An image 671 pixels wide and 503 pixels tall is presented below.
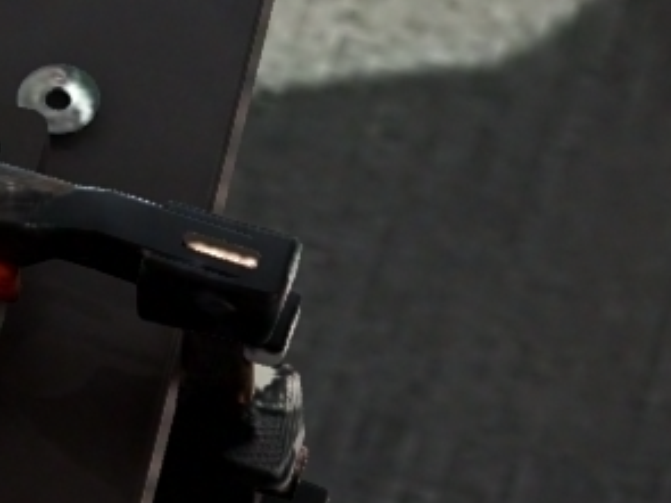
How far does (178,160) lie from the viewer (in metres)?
0.973

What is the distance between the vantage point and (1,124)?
962mm

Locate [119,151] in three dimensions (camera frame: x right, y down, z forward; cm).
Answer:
(-5.4, -2.5, 97.4)

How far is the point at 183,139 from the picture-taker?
97.6 cm

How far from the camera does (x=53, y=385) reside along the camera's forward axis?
0.938m

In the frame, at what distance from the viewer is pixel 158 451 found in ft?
3.087

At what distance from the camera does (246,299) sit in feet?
2.973

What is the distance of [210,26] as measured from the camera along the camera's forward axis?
0.994 metres

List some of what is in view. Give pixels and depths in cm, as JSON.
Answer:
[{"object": "washer", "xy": [73, 112], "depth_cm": 97.6}]

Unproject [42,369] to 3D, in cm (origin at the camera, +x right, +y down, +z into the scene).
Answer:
(-7.1, 2.8, 94.1)

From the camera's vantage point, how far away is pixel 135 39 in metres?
0.991
